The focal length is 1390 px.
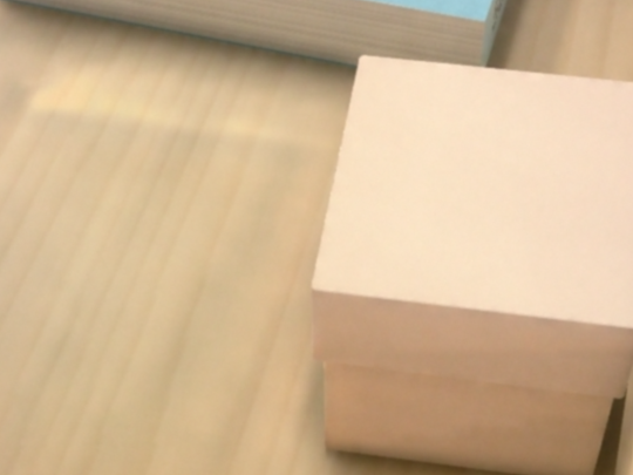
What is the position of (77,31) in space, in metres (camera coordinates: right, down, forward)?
(-0.061, -0.052, 0.352)

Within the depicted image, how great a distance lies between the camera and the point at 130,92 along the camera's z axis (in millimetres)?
337

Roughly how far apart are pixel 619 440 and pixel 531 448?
0.023 meters

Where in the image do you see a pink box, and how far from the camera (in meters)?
(481,236), 0.238 meters

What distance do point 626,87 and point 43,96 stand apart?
5.72 inches

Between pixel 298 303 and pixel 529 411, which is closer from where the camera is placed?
pixel 529 411

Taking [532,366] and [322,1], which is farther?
[322,1]

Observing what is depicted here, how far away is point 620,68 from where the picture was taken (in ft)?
1.119

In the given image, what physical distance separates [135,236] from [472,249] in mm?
97

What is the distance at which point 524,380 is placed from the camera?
24.0cm

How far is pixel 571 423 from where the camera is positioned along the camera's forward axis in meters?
0.250

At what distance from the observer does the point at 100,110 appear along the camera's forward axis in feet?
1.092

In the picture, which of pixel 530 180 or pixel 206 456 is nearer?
pixel 530 180

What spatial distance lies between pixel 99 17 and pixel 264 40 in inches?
1.75

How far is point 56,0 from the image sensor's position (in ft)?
1.166

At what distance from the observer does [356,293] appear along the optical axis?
230 mm

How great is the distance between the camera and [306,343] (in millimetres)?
287

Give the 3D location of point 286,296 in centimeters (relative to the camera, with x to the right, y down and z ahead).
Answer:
(-0.6, 1.2, 29.5)
